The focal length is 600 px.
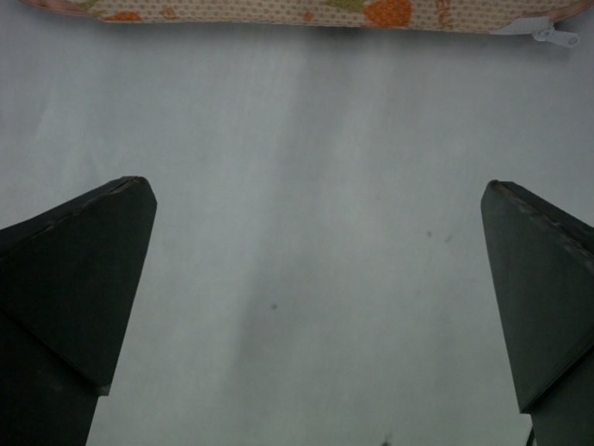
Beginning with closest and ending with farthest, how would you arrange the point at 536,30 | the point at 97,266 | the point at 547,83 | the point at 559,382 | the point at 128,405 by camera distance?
the point at 559,382 → the point at 97,266 → the point at 536,30 → the point at 547,83 → the point at 128,405

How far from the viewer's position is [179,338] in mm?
313

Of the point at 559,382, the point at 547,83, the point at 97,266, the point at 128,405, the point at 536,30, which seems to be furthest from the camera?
the point at 128,405

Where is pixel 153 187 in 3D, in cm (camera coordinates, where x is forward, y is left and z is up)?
(30.3, 7.1, 1.8)

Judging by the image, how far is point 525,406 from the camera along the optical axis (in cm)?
12.1

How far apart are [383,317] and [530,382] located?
18.4cm

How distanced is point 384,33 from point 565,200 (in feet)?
0.391

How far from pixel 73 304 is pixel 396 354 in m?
0.214

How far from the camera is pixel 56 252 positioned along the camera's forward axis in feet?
0.363

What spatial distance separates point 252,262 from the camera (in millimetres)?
304

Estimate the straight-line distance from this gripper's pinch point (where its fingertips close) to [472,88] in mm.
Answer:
167

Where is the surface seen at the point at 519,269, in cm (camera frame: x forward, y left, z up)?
(12.2, -4.6, -1.0)

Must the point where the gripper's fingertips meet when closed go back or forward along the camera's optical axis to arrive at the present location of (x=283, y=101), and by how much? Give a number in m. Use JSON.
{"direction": "forward", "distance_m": 0.147}

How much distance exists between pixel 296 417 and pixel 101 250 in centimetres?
21.3

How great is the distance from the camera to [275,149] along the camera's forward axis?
294 mm

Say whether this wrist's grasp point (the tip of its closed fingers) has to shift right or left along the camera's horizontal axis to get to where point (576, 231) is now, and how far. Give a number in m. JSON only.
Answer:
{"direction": "right", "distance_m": 0.044}

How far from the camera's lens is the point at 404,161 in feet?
0.948

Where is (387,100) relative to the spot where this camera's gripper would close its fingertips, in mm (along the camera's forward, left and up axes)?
(143, -39, 46)

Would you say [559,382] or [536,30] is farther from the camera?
[536,30]

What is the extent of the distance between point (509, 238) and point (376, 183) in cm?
16.6

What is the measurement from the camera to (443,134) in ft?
0.936

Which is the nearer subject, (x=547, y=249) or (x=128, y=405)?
(x=547, y=249)

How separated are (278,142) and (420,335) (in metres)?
0.120

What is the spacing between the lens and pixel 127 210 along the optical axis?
13.9cm

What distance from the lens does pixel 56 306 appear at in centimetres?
11.1

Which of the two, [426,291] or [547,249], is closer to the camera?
[547,249]

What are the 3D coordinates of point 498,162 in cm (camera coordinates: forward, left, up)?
(28.5, -9.8, 2.9)
